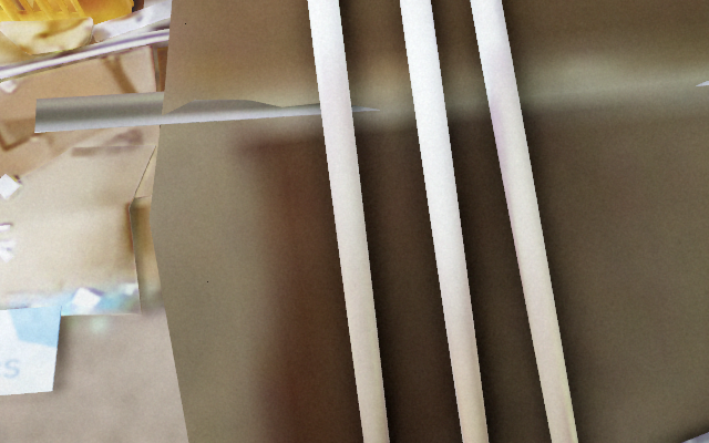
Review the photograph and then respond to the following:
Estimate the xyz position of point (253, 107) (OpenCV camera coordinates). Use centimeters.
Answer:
(-4.0, -4.4, 26.8)

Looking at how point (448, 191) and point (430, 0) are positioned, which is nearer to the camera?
point (448, 191)

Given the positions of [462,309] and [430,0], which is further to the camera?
[430,0]

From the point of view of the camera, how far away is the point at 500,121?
25.7 cm

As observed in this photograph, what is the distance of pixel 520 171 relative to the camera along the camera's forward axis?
25.1cm

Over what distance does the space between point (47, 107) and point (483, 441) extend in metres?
0.20

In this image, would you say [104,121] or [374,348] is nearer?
[374,348]

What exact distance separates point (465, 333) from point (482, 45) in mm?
112

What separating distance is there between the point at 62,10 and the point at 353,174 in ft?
1.68

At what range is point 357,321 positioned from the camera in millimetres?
233

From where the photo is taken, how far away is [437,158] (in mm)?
249

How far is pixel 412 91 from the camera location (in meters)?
0.26

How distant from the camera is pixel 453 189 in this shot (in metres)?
0.25

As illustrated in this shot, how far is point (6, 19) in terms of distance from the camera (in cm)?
65.1

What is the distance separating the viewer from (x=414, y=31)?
261 mm

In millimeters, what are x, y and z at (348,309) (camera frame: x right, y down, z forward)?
(-2, 30, 236)
